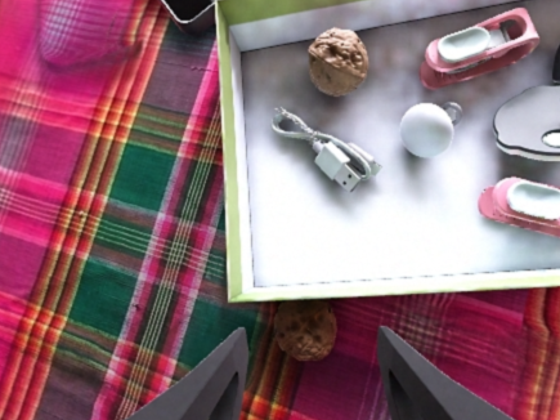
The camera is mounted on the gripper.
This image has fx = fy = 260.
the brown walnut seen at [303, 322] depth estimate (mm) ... 117
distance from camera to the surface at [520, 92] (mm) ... 134
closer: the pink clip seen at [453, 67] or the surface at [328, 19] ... pink clip seen at [453, 67]
